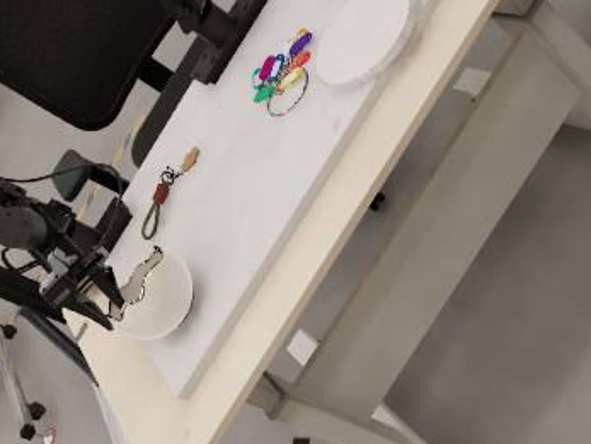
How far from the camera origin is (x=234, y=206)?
42.79 inches

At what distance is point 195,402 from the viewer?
3.238ft

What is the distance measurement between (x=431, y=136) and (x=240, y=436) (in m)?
0.866

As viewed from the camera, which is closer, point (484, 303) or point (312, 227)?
point (312, 227)

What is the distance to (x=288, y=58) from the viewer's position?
1150 millimetres

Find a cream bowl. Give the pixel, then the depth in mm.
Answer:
(160,307), 984 mm

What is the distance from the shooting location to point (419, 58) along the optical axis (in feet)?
3.169

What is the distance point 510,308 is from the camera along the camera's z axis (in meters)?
1.453

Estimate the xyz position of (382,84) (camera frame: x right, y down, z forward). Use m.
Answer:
(0.112, -0.183, 0.982)

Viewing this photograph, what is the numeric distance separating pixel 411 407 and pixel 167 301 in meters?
0.708

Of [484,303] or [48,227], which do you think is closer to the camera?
[48,227]

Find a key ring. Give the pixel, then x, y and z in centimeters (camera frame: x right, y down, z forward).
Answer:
(269, 67), at (-4.3, -25.0, 117.7)

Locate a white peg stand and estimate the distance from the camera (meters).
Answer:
(375,22), 1.006 meters

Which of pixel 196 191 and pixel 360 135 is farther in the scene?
pixel 196 191

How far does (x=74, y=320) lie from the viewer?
1349 millimetres

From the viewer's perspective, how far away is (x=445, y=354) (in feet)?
4.950

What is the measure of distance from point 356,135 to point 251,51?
0.362 meters

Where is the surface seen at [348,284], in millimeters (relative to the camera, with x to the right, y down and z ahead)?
(122, 150, 1782)

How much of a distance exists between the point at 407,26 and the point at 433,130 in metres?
0.865

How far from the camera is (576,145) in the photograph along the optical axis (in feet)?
4.949
